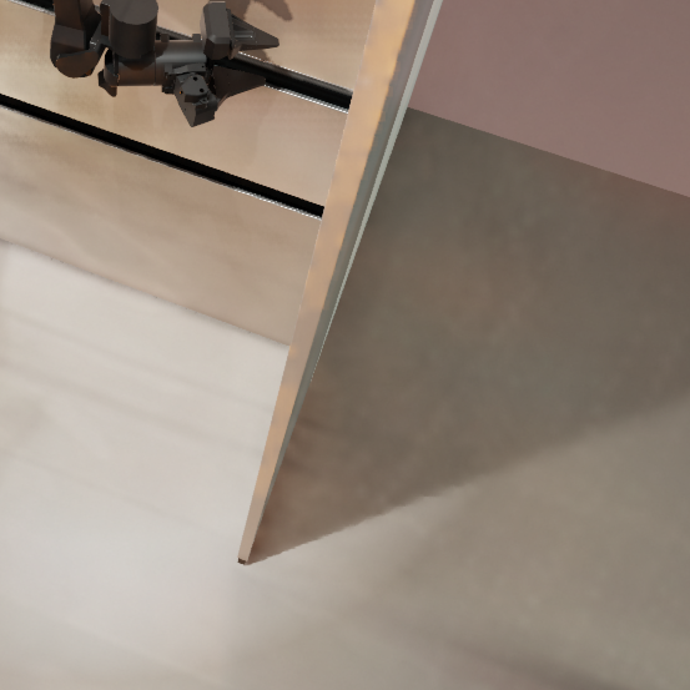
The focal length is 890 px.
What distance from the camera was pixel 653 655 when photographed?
1765 mm

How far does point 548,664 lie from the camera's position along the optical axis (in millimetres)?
1726

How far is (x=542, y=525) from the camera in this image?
6.009 feet

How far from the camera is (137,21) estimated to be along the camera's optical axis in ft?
3.190

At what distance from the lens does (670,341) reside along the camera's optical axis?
6.755ft

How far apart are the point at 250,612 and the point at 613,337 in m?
0.982

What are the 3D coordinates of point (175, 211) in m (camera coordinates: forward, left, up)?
(1.560, 0.305, 0.240)

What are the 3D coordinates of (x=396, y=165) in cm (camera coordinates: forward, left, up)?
(215.0, -12.3, 44.0)

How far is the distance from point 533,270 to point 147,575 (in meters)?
1.074

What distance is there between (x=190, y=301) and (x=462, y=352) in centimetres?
59.4

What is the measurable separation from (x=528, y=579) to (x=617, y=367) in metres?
0.513

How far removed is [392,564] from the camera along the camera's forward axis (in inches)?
68.91

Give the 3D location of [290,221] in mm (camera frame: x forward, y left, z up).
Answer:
(1475, 93, 208)

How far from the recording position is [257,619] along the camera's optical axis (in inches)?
65.66

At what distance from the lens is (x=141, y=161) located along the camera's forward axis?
1.453m

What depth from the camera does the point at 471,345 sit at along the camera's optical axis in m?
1.974
